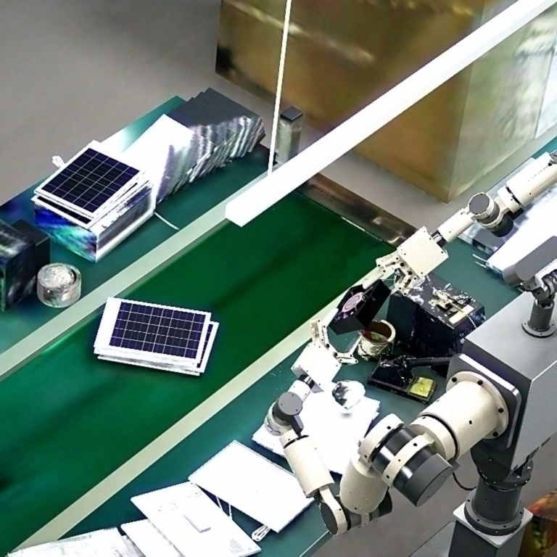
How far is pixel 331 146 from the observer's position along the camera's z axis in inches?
146.68

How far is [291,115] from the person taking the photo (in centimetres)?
525.4

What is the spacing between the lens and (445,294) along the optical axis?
476.1 centimetres

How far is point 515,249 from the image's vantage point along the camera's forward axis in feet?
16.848

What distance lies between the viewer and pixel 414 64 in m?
6.275

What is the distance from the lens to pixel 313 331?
4.446 meters

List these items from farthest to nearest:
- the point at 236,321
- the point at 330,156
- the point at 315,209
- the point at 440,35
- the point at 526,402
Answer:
1. the point at 440,35
2. the point at 315,209
3. the point at 236,321
4. the point at 526,402
5. the point at 330,156

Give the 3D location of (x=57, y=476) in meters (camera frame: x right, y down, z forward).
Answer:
(-0.497, 0.447, 4.463)

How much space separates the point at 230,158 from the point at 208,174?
0.081 meters

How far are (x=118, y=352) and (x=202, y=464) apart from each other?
39.2 centimetres

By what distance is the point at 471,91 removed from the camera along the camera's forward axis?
6.201 meters

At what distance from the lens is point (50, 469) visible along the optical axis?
4477 millimetres

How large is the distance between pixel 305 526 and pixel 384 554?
99.2 centimetres

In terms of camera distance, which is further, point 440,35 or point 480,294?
point 440,35

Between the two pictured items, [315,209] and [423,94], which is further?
[315,209]

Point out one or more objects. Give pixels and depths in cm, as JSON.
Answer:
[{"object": "white rectangular panel", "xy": [189, 534], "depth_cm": 428.4}, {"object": "black fan", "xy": [349, 319], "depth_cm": 445.2}, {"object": "black iron stand", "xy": [387, 380], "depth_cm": 472.7}]

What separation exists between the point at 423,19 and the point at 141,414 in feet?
6.707

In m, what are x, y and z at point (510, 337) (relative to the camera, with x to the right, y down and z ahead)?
(0.482, 0.123, 4.118)
